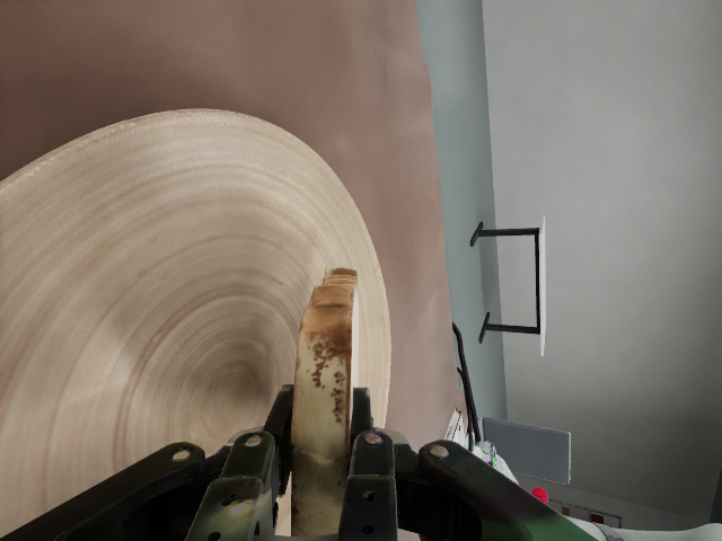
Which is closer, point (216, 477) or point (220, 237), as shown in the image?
point (216, 477)

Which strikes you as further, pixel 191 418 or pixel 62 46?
pixel 191 418

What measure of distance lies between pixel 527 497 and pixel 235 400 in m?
0.173

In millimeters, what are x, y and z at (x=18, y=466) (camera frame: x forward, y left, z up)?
(124, 110, -63)

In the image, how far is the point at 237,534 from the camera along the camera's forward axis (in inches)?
2.89

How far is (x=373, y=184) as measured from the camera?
411 mm

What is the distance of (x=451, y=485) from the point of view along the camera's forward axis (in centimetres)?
9.7

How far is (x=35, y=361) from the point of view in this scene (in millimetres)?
126

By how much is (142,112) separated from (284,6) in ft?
0.512

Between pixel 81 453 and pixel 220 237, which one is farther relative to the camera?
pixel 220 237

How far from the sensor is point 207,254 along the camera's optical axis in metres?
0.193

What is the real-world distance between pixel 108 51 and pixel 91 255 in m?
0.099

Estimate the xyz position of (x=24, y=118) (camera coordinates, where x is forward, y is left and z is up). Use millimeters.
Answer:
(145, 126, 57)

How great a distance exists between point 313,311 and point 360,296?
16.0cm

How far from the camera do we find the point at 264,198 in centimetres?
21.7

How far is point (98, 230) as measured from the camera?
0.138 meters

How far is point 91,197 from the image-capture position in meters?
0.130
